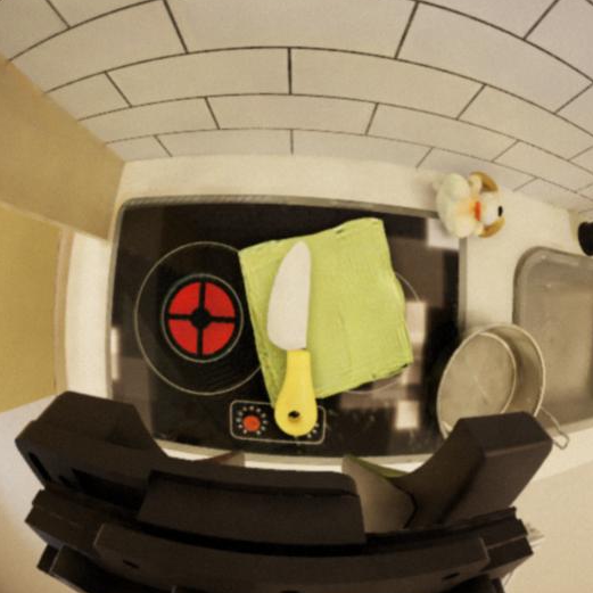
Query: How far is the silver container seen at (466, 371) from where the picture was taken?
Result: 7.9 in.
Query: Range to the green cloth seen at (348, 288)?
Result: 7.8 in.
Query: How much is the distance from point (175, 413) to the green cloth seen at (348, 288)?
Result: 6.1 in.
Query: What's the distance to point (589, 132) from the camera position?
Result: 4.1 in.
Query: What's the spatial distance between the silver container seen at (466, 371) and the yellow-handled knife seen at (293, 268)?
Result: 5.9 in.
